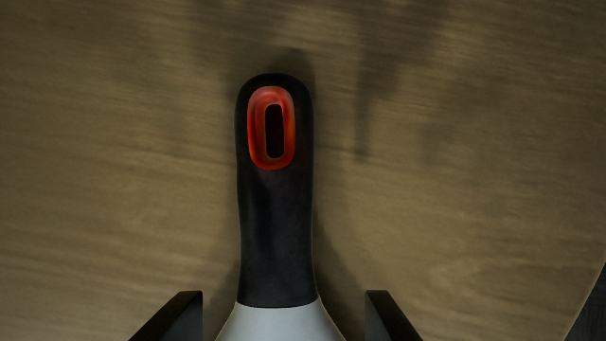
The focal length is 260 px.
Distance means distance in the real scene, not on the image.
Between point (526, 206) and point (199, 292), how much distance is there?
16.4cm

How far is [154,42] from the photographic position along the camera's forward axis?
137mm

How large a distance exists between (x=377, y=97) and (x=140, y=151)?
128mm

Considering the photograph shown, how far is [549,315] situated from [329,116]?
0.16 m

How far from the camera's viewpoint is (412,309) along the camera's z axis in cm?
14.0

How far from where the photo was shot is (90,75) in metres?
0.14

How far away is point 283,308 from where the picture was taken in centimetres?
10.7

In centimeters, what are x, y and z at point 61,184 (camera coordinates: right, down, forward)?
(-12.7, 0.7, 13.8)

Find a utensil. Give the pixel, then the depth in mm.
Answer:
(264, 221), 108 mm

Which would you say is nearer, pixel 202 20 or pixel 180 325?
pixel 180 325

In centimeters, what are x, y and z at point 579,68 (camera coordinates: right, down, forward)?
(14.7, -5.4, 13.9)

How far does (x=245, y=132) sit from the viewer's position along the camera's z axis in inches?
4.42

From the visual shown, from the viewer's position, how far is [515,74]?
13.9 cm

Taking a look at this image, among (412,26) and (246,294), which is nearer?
(246,294)

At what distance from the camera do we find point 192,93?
0.14 m

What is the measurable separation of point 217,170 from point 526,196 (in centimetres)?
16.5

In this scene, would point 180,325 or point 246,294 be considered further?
point 246,294

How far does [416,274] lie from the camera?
140mm
